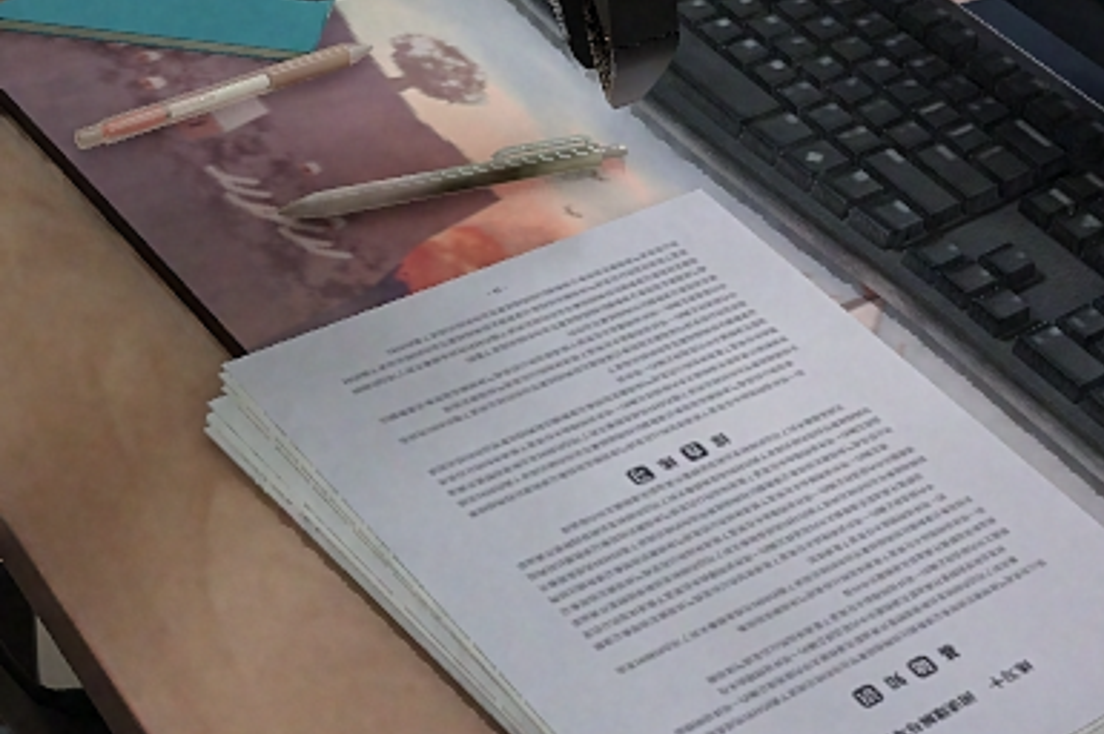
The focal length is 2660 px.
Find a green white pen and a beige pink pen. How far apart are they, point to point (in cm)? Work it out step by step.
Green white pen: pixel (595, 156), depth ≈ 108.4 cm
Beige pink pen: pixel (205, 98), depth ≈ 107.8 cm
Gap across the image ≈ 15.9 cm
Depth gap = 108.4 - 107.8 = 0.6 cm
Total distance = √(gap across the image² + depth gap²) = √(15.9² + 0.6²) = 15.9 cm
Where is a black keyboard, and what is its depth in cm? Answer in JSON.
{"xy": [939, 176], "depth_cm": 107.5}
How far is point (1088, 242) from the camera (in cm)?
105.1
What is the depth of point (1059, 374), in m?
0.98
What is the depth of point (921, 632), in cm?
87.4
